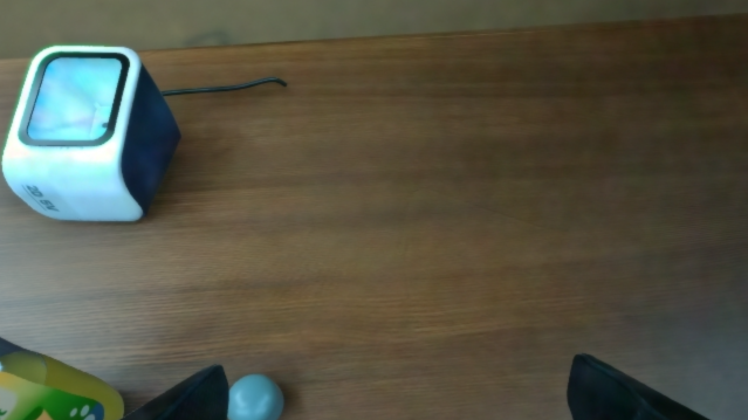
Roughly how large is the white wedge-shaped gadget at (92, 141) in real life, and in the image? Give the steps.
True size ≈ 14.6 cm
Endpoints: (69, 219), (122, 46)
Size in pixels = √((122 - 69)² + (219 - 46)²) = 181 px
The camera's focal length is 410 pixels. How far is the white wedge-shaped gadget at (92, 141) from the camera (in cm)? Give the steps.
Depth = focal length × true size / size in pixels = 410 × 14.6 / 181 = 33.1 cm
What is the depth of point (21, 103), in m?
0.314
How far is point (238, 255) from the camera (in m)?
0.323
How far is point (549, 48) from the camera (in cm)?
49.3
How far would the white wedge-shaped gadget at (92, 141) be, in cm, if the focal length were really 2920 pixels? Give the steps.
Depth = focal length × true size / size in pixels = 2920 × 14.6 / 181 = 235.5 cm
